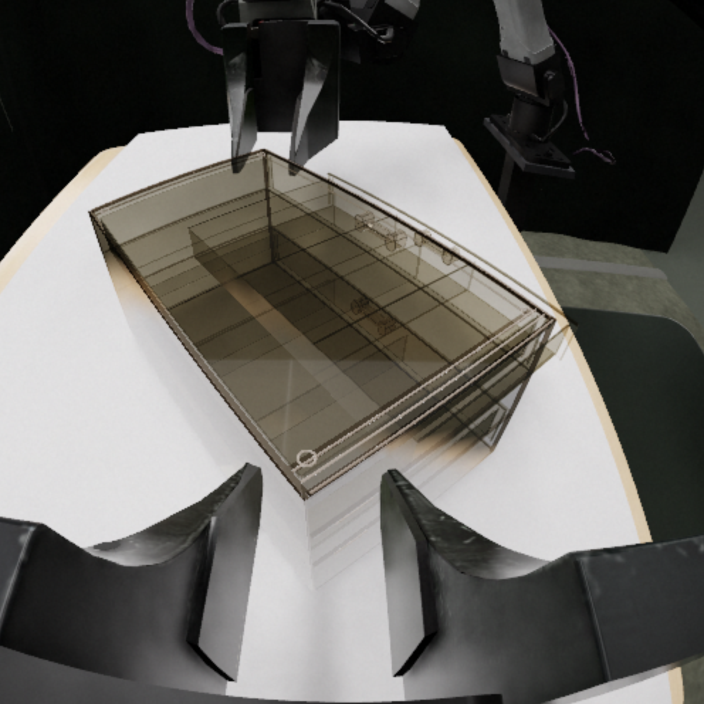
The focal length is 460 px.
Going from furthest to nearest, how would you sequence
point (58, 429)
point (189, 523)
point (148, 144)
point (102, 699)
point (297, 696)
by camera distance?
point (148, 144), point (58, 429), point (297, 696), point (189, 523), point (102, 699)

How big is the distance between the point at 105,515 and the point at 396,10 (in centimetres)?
49.1

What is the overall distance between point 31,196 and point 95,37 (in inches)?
24.24

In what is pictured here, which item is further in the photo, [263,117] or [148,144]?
[148,144]

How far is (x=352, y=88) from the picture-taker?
1430 millimetres

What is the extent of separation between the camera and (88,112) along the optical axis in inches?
53.71

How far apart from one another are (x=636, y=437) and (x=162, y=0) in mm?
1693

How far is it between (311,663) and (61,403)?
23.3 cm

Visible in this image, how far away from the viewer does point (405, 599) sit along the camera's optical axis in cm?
9.4

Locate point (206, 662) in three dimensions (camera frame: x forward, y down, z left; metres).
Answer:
(0.079, 0.066, 0.030)

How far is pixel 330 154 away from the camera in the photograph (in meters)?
0.570

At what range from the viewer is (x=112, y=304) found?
0.345 metres

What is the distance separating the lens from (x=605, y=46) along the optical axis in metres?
1.252

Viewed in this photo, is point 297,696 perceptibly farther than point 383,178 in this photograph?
No

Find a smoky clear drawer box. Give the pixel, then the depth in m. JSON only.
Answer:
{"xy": [427, 362], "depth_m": 0.166}

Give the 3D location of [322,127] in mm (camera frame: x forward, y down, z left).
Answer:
(325, -173, 20)

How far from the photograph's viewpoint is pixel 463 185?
1.704 feet

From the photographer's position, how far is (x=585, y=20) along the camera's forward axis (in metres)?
1.188
